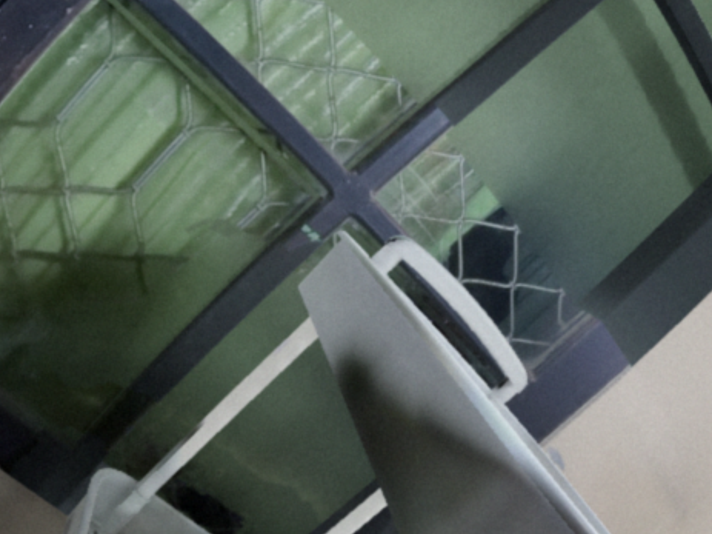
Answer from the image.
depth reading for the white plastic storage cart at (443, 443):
0.231 m
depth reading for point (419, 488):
0.223 m
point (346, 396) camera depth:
0.312 m
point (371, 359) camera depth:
0.320 m
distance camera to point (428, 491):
0.218 m
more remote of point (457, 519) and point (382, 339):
point (382, 339)
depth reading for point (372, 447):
0.264 m
